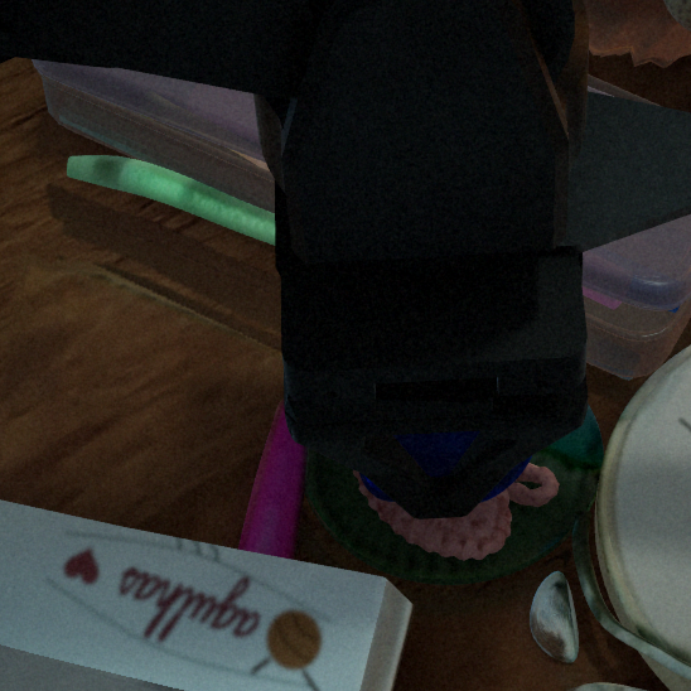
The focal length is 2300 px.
| 3D distance between the mint green stick at 150,174 and pixel 487,228 | 20.1 centimeters |
| farther object (pixel 301,126 | pixel 448,470) | pixel 448,470 |
| pixel 256,617 depth value | 54.7 centimeters |
| depth to pixel 298,498 | 60.0 centimeters |
| depth gap the mint green stick at 150,174 vs pixel 375,127 | 20.6 centimeters |
| spatial distance pixel 301,126 to pixel 375,127 | 1.4 centimeters |
| pixel 487,228 compared to pixel 399,497, nearer | pixel 487,228 |
| Euclidean distance pixel 298,498 to pixel 256,617 | 5.9 centimeters |
